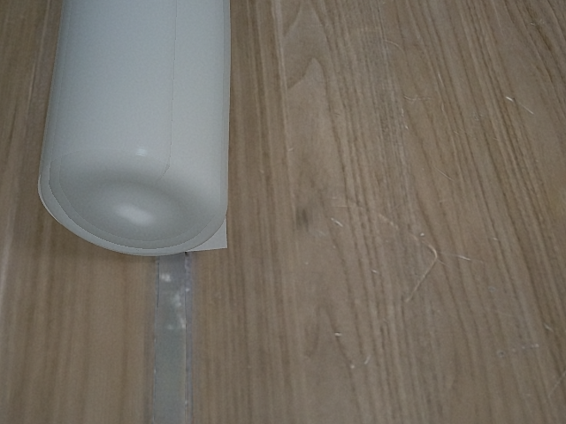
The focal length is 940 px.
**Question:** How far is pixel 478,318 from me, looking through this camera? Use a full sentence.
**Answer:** In this image, the depth of pixel 478,318 is roughly 56.4cm.

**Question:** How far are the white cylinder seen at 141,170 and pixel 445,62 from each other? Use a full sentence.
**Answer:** The vector from the white cylinder seen at 141,170 to pixel 445,62 has a length of 30.5cm.

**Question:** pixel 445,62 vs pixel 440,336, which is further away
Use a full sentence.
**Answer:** Of the pair pixel 445,62 and pixel 440,336, the one farther out is pixel 445,62.

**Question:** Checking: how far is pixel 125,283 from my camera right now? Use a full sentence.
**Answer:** From the lens, pixel 125,283 is about 55.2cm away.

